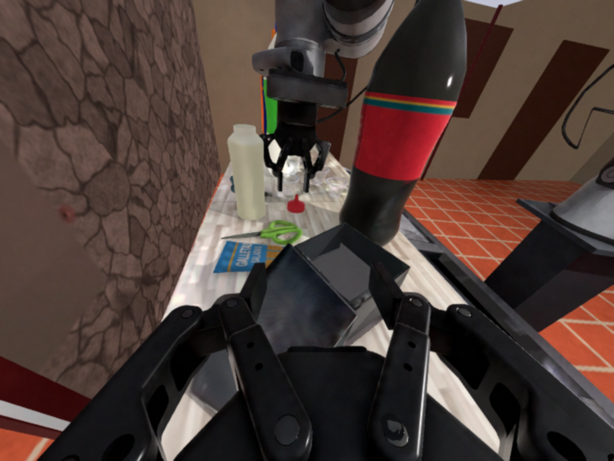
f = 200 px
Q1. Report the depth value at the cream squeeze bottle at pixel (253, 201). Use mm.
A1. 362 mm.

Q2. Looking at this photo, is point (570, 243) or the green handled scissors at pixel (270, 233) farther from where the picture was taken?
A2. Point (570, 243).

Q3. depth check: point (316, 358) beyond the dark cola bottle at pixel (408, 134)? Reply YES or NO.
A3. NO.

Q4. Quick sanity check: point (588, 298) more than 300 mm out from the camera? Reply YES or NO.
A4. YES.

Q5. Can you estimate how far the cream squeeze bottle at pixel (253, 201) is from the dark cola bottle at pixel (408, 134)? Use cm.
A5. 25.9 cm.

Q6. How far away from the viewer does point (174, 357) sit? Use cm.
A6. 8.6 cm.

